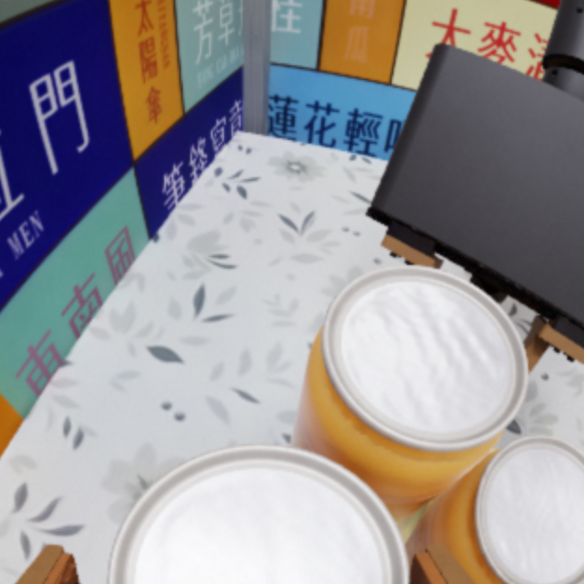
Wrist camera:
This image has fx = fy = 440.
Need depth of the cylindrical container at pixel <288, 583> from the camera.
7.4 cm
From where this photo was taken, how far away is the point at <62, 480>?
26.6 cm
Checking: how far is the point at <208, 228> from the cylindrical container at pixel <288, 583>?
41.6 cm
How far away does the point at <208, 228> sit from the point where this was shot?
46.0 cm
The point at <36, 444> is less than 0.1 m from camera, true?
No
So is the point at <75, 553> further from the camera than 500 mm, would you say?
No
